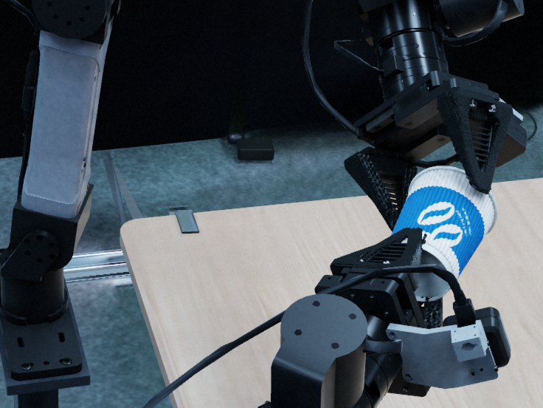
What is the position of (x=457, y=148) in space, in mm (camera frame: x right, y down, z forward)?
(145, -44, 1132)

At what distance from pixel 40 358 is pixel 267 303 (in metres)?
0.253

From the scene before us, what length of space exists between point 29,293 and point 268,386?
0.823ft

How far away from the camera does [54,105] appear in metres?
1.302

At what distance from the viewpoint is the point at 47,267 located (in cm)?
138.5

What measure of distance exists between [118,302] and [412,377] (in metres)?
1.456

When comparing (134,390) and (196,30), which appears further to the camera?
(196,30)

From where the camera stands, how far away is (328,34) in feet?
9.080

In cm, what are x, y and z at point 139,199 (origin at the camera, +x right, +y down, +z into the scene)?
(-24.7, -0.9, 271.1)

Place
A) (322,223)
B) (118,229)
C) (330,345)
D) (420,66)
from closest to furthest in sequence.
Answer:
(330,345) < (420,66) < (322,223) < (118,229)

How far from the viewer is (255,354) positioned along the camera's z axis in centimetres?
145.4

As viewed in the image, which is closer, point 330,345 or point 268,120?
point 330,345

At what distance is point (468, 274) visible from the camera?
158.9cm

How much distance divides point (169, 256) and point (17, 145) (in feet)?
4.193

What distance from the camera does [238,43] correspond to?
2.766m

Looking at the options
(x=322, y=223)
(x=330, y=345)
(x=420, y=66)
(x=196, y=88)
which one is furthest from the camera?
(x=196, y=88)

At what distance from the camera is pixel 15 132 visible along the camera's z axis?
9.079 feet

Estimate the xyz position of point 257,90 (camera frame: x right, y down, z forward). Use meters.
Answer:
(-0.028, -0.219, 2.801)

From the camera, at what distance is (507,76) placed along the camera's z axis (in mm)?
2974

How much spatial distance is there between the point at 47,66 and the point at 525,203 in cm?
67.0

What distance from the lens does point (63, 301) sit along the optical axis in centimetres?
146.2

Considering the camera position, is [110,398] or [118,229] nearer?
[110,398]

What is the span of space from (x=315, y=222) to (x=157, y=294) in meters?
0.224
